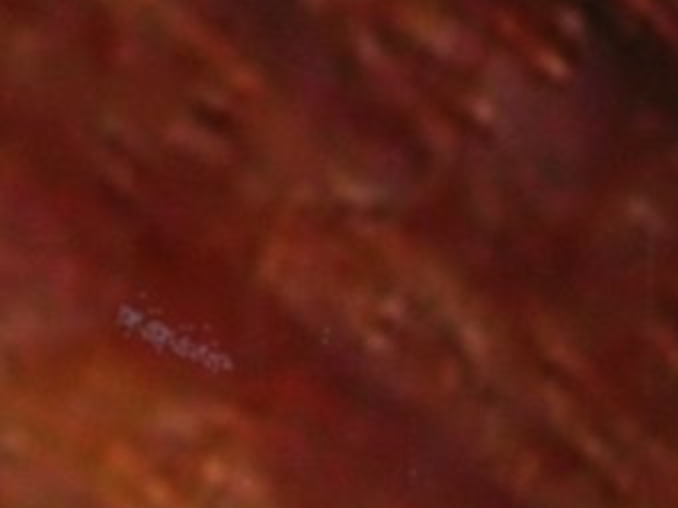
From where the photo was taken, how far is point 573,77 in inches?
8.02

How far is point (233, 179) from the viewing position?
0.660 ft

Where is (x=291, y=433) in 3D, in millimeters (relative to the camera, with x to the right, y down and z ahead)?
(-7, 28, 214)

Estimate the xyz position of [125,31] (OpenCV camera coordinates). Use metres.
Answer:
(-0.030, -0.032, 0.193)

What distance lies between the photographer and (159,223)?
20.1 cm

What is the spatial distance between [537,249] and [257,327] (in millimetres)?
45

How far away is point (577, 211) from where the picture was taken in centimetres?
21.0

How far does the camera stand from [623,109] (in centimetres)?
20.6

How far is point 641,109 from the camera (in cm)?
20.7

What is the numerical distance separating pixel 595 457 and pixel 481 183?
2.06 inches

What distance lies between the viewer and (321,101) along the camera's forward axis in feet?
0.66

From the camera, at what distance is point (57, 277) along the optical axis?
20.2 cm

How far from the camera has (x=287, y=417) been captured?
0.698 feet

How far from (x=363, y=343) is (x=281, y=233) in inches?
0.88

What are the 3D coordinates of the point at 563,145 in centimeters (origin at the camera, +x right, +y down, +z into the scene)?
(3.5, -1.7, 20.7)

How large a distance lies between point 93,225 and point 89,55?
0.98 inches

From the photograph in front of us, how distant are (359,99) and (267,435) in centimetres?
5.5
